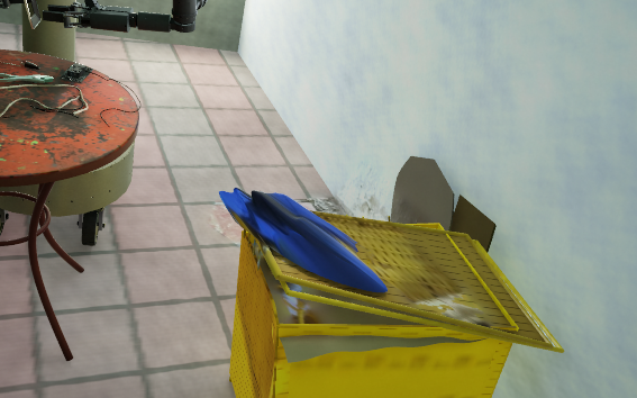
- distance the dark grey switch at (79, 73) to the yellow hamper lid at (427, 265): 4 feet.
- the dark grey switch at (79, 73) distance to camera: 6 feet.
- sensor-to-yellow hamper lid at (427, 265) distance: 6 feet.
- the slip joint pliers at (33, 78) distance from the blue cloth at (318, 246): 3 feet.
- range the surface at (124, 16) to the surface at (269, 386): 3 feet.
